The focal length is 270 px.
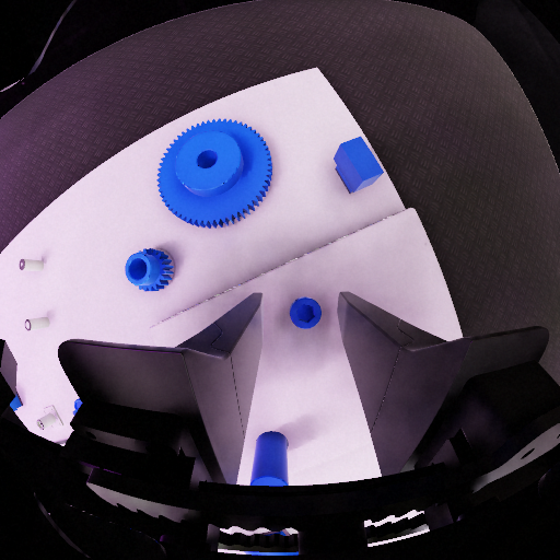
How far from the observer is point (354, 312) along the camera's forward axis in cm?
8.9

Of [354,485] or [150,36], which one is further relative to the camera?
[150,36]

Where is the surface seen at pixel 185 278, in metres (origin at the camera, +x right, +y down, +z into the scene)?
(-0.050, -0.001, 0.138)

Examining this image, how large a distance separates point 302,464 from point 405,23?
34.8 centimetres

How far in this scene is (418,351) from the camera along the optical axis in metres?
0.053

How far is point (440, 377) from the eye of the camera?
4.4 cm

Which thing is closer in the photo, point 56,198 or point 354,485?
point 354,485

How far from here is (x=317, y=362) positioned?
0.406 ft

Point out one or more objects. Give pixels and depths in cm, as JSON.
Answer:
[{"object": "blue small peg", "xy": [302, 316], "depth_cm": 11.4}, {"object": "blue cylinder peg", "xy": [272, 470], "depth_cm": 9.1}, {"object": "blue block", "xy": [352, 158], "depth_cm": 11.2}]

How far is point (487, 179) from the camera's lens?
145 millimetres

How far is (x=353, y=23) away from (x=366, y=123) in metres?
0.114

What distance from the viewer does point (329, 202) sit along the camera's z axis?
138 mm

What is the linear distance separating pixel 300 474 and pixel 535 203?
26.7 cm

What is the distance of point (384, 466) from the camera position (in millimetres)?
64

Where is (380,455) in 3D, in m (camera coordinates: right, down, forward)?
(0.031, 0.054, 0.067)

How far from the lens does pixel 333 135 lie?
5.47 inches

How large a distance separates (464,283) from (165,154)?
0.636 ft
